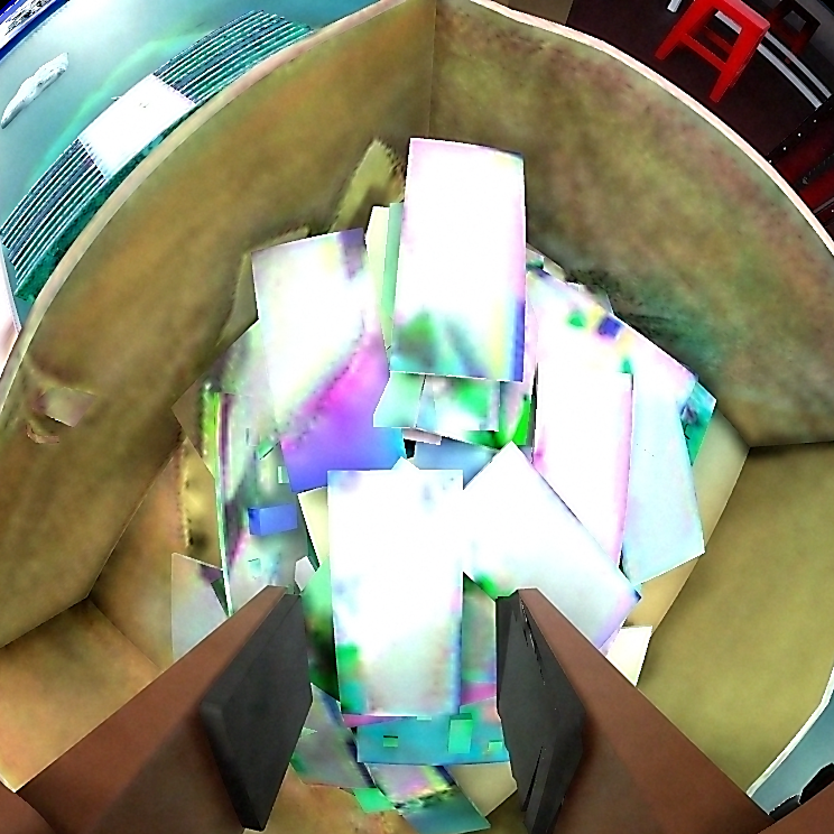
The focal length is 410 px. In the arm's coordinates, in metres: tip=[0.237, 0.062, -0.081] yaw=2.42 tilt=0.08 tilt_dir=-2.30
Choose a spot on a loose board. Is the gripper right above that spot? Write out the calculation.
Loose board: pixel (415, 655)
Spot straight below the gripper: (402, 635)
Gap right in the picture ≈ 0.003 m
Gap up in the picture ≈ -0.005 m
Picture right, in the arm's axes = (cos(yaw), sin(yaw)) = (cos(2.42), sin(2.42)) = (-0.751, 0.661)
Picture up, in the arm's axes = (-sin(yaw), cos(yaw)) = (-0.661, -0.751)
Move = gap right × picture right + gap up × picture up = 0.003 × (-0.751, 0.661) + (-0.005) × (-0.661, -0.751) = (0.001, 0.006) m
Goal = tip + move = (0.237, 0.062) + (0.001, 0.006) = (0.238, 0.068) m
Length of the move = √(0.001² + 0.006²) = 0.006 m
Lined up (within 0.02 m)? 0.006 < 0.02, so yes
